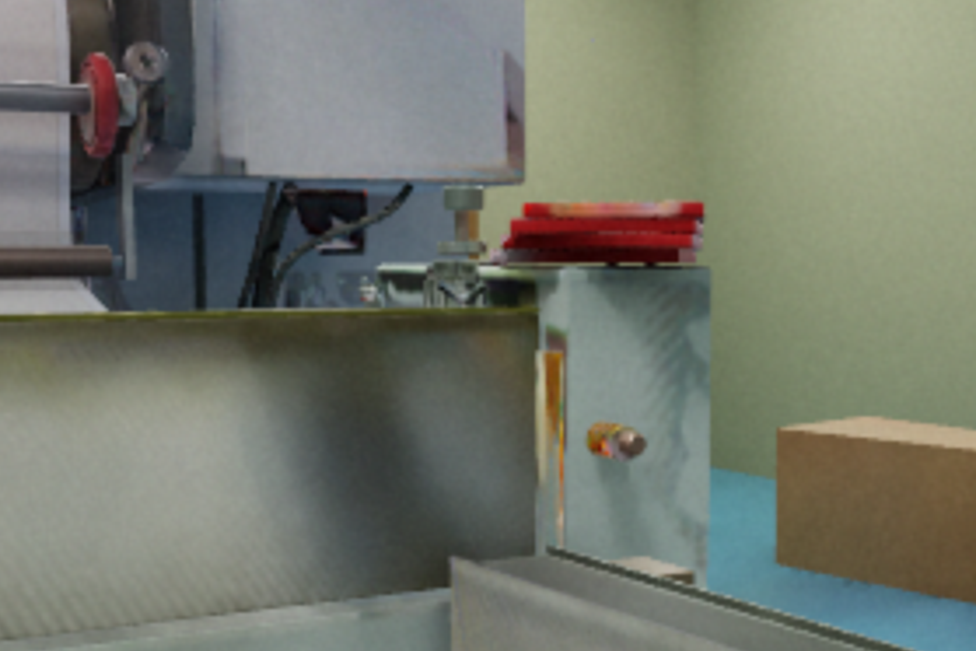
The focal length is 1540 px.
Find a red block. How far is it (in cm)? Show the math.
Pixel: (603, 225)
Edges: (510, 232), (703, 232)
Apparent span = 703 − 510 = 193 px
Actual span ≈ 7.8 cm
Distance from the camera = focal length × actual span / apparent span = 1540 × 7.8 / 193 = 62.2 cm
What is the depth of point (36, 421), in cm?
53.7
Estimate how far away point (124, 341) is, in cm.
55.0
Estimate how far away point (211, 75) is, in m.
1.334
